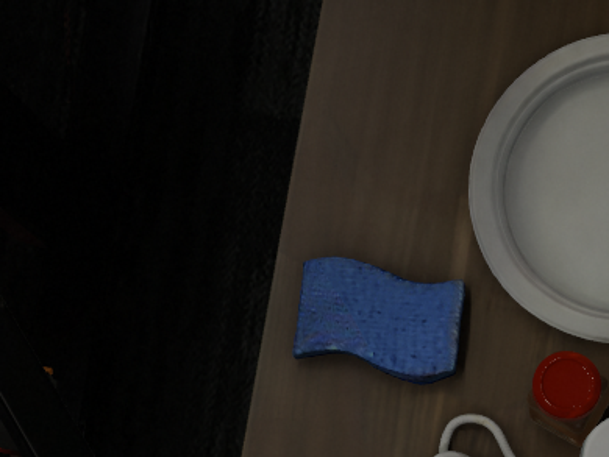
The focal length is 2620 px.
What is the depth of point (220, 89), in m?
2.92
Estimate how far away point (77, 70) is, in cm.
287.4
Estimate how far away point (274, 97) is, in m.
2.91
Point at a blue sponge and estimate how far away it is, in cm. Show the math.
Location: (428, 348)
Opposite edges: (298, 305), (459, 335)
Size in pixels = √((459 − 298)² + (335 − 305)²) = 164 px
True size ≈ 11.0 cm
Depth = focal length × true size / size in pixels = 2620 × 11.0 / 164 = 175.7 cm
